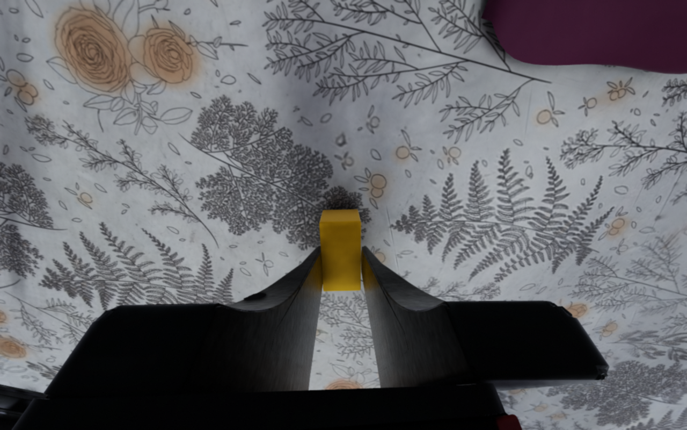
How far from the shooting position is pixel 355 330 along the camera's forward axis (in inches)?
7.66

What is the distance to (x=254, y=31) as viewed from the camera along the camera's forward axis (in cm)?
11.8

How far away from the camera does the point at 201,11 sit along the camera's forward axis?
115 millimetres

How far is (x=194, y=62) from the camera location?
0.122m

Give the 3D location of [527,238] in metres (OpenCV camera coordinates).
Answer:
(0.141, 0.018, 0.163)

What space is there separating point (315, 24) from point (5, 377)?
42.9 centimetres

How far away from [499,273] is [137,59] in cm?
28.5

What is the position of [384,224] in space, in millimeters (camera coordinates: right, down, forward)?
(30, 7, 158)

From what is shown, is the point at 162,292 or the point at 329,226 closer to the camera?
the point at 329,226

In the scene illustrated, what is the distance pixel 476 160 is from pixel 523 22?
6.9 centimetres

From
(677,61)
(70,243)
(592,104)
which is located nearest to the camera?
(677,61)

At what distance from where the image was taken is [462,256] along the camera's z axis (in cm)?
16.8

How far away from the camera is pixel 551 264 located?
0.562ft

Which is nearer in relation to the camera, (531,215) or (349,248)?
(349,248)

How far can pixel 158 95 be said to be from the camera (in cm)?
12.8

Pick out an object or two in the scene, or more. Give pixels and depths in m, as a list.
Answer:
- yellow block [334,245]: 0.132 m

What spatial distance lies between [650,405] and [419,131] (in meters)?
0.403

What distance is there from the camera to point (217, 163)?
0.142 metres
